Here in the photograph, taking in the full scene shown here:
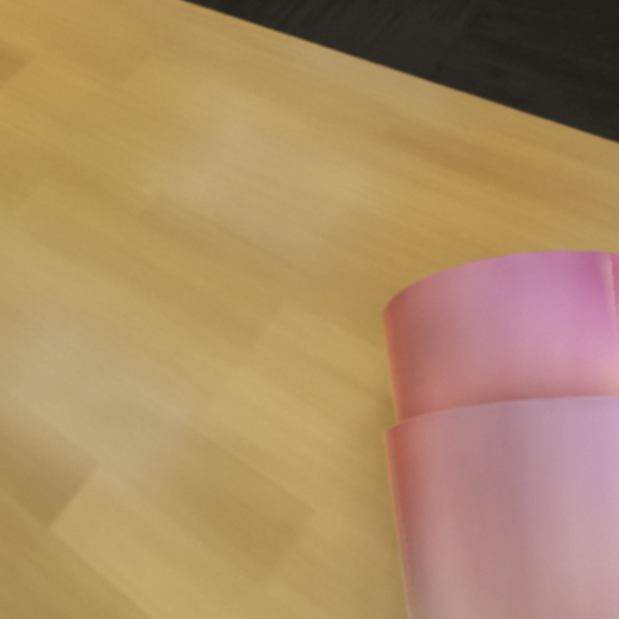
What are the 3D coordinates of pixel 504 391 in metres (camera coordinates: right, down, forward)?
(0.040, 0.017, 0.122)

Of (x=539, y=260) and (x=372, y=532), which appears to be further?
(x=372, y=532)

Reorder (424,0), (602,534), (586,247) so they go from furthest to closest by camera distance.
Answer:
(424,0) > (586,247) > (602,534)

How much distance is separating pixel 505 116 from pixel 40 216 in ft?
0.659

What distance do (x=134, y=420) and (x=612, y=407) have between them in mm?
158

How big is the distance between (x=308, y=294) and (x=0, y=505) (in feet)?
0.408

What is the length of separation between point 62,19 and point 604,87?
3.655 feet

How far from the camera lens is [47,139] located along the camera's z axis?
0.968ft

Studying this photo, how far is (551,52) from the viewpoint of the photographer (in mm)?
1225

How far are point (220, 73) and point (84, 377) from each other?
156 mm

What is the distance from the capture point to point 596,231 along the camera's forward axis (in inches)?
8.34

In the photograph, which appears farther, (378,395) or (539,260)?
(378,395)

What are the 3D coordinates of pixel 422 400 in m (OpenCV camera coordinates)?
(0.026, 0.020, 0.136)

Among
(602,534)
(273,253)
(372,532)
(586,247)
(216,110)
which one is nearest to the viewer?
(602,534)

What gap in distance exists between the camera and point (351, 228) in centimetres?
23.5

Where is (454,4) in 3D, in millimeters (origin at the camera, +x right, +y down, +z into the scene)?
(327, -686, 1351)

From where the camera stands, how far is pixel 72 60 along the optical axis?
320mm

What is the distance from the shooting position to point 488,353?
0.411 ft

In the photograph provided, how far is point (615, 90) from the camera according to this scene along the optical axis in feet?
3.754

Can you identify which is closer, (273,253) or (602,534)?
(602,534)

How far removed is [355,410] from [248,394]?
0.038 meters

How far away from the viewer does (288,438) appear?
0.201m

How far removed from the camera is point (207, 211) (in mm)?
254
